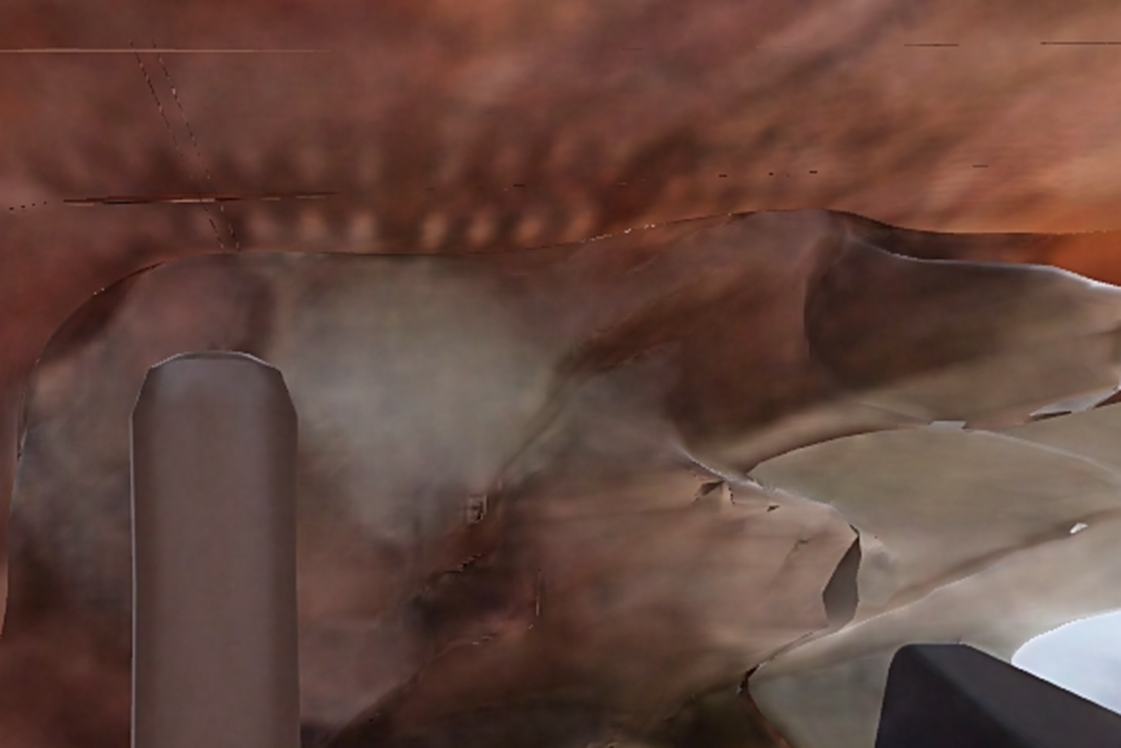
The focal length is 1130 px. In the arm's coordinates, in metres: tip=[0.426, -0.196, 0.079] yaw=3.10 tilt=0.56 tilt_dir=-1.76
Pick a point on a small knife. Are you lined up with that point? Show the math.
Small knife: pixel (245, 495)
Spot straight below the gripper: (264, 691)
Offset right in the picture ≈ -0.003 m
Offset up in the picture ≈ 0.023 m
Picture right, in the arm's axes = (cos(yaw), sin(yaw)) = (cos(3.10), sin(3.10)) = (-0.999, 0.042)
Picture up, in the arm's axes = (-sin(yaw), cos(yaw)) = (-0.042, -0.999)
Move = offset right × picture right + offset up × picture up = -0.003 × (-0.999, 0.042) + 0.023 × (-0.042, -0.999) = (0.002, -0.023) m
Target = tip + move = (0.426, -0.196) + (0.002, -0.023) = (0.428, -0.219) m
Distance to move = √(0.002² + (-0.023)²) = 0.023 m
Lined up (within 0.02 m)? 0.023 ≥ 0.02, so no
